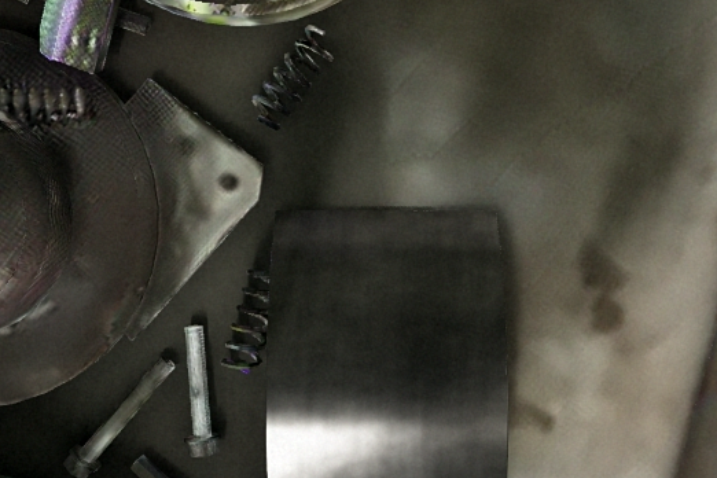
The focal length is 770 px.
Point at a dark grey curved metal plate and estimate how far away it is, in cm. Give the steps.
Pixel: (388, 393)
Endpoints: (265, 402), (507, 402)
Span in the image = 507 - 265 = 242 px
Real span ~ 6.3 cm
Distance = focal length * real span / span in the image = 770 * 6.3 / 242 = 20.0 cm
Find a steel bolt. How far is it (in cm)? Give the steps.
Pixel: (88, 464)
Endpoints: (70, 473), (174, 366)
Span in the image = sqrt((174 - 70)**2 + (473 - 366)**2) = 149 px
Real span ~ 4.1 cm
Distance = focal length * real span / span in the image = 770 * 4.1 / 149 = 21.2 cm
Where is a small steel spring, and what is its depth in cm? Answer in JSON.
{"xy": [308, 62], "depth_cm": 21.0}
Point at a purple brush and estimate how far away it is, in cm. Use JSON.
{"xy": [73, 25], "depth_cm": 20.3}
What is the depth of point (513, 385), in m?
0.226
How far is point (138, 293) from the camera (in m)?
0.216
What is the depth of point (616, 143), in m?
0.222
